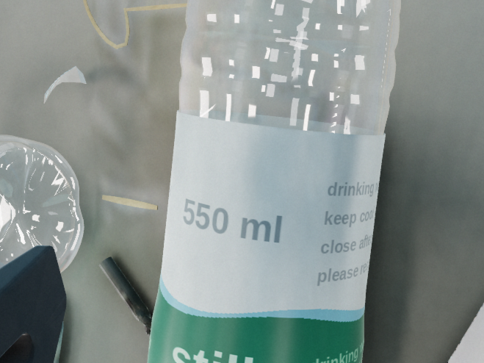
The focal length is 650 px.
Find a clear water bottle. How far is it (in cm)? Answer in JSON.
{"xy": [264, 65], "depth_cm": 16.0}
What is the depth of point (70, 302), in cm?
26.0
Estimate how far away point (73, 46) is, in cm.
25.7
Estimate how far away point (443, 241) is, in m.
0.205
